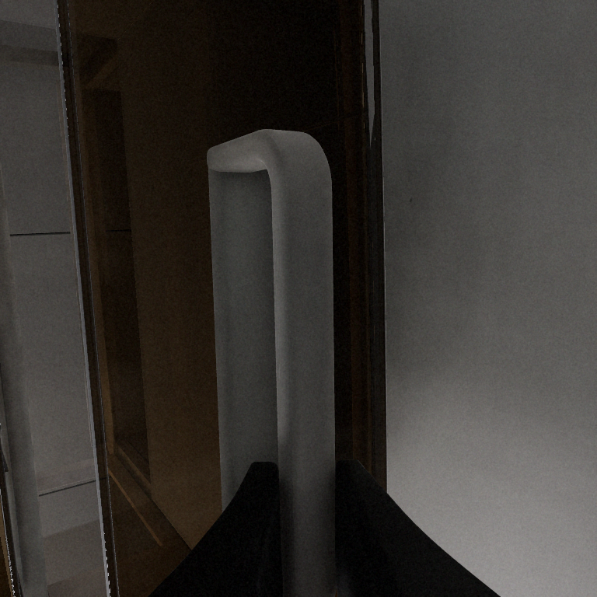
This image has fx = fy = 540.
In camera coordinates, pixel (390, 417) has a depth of 31.5 centimetres.
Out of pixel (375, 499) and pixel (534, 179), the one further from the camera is pixel (534, 179).
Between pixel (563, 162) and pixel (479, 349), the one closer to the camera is pixel (563, 162).
